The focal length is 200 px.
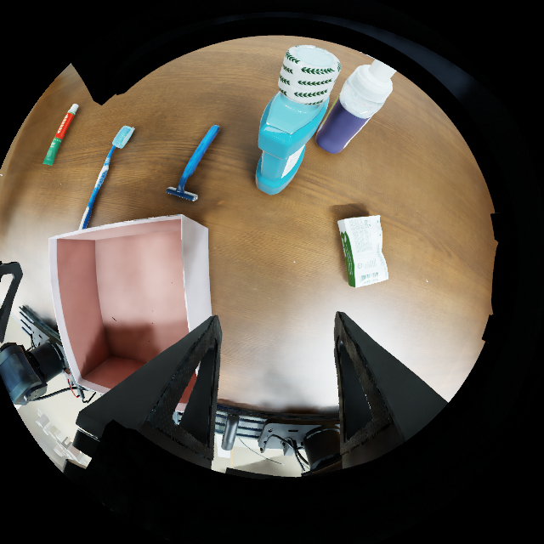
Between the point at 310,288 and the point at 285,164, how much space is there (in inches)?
5.99

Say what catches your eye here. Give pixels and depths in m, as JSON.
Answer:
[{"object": "pump bottle", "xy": [337, 131], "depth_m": 0.184}, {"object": "teal mouthwash bottle", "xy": [280, 126], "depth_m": 0.102}]

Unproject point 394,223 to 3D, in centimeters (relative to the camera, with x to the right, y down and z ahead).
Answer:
(18.2, -7.1, 25.3)

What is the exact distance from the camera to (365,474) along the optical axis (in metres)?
0.008

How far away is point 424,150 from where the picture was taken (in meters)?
0.247

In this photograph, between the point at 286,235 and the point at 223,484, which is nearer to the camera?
the point at 223,484

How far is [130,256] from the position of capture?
0.223 m

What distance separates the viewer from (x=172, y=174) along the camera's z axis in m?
0.221

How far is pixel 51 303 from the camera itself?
0.213m

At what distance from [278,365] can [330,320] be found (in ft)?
0.313

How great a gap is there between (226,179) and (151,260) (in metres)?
0.141

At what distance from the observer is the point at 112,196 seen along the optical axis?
0.214 metres

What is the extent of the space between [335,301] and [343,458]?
20.6cm

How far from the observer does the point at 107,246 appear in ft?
0.715

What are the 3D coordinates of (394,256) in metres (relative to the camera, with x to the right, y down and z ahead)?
(0.182, -0.023, 0.257)

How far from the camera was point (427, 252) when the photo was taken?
26.3 centimetres

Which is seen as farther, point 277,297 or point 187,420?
point 277,297

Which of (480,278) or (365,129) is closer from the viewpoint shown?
(365,129)
